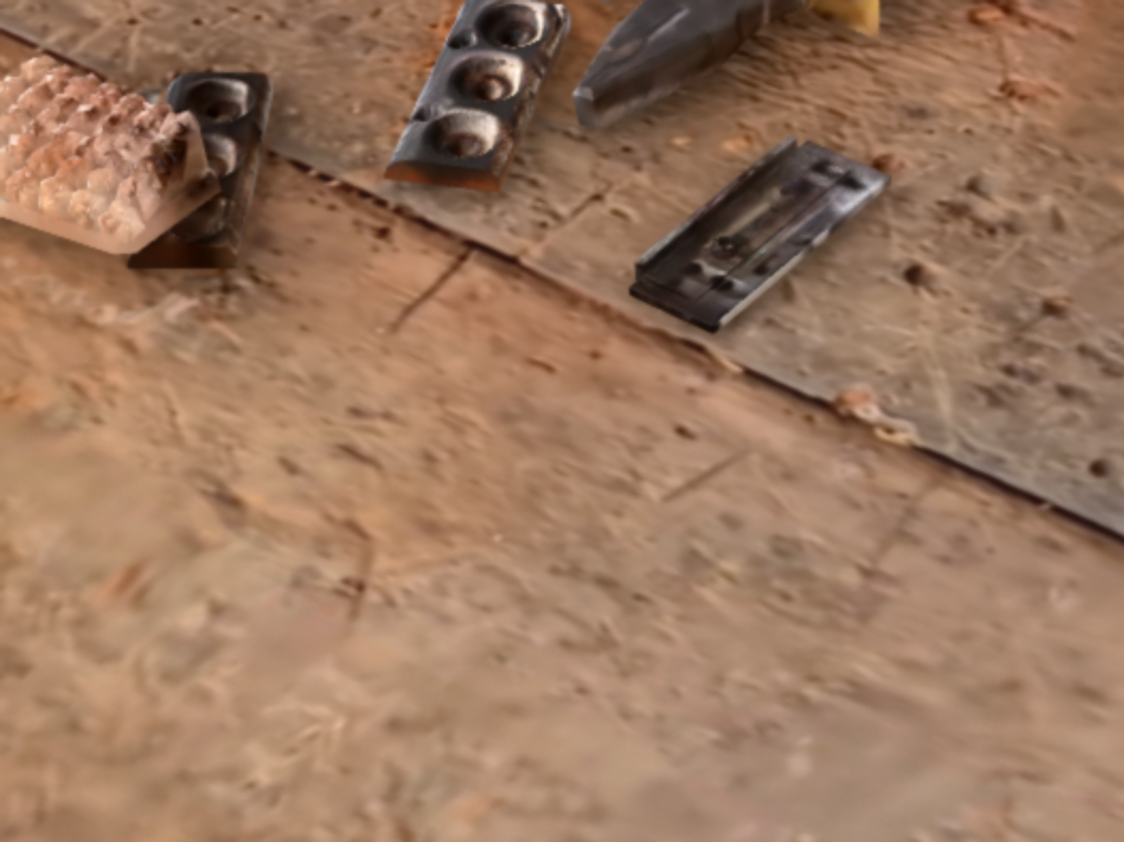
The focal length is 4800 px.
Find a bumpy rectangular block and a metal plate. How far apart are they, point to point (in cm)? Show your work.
Bumpy rectangular block: pixel (54, 118), depth ≈ 139.6 cm
Metal plate: pixel (510, 39), depth ≈ 146.1 cm
Difference in the image plane ≈ 13.2 cm
Depth difference = 146.1 − 139.6 = 6.5 cm
Total distance = √(difference in the image plane² + depth difference²) = √(13.2² + 6.5²) = 14.7 cm
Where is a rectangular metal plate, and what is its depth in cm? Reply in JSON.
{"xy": [694, 284], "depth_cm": 136.5}
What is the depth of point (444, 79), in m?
1.43
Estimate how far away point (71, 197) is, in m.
1.37
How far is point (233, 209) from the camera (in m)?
1.39
